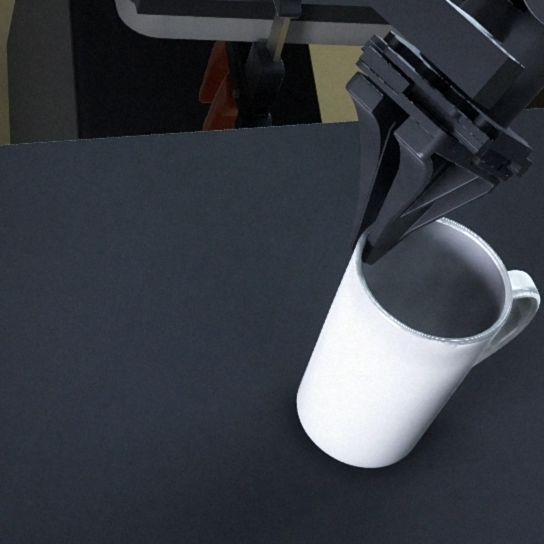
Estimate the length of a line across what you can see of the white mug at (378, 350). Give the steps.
True size ≈ 14.2 cm
Endpoints: (305, 430), (481, 239)
Apparent size = √((481 - 305)² + (430 - 239)²) = 260 px
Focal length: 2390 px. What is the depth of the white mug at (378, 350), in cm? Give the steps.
Distance from the camera = focal length × true size / apparent size = 2390 × 14.2 / 260 = 130.5 cm
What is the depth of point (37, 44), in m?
2.219
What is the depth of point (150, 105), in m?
1.965
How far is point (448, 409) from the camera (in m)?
1.320
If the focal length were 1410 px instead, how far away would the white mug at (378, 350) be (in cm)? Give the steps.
Distance from the camera = focal length × true size / apparent size = 1410 × 14.2 / 260 = 77.0 cm
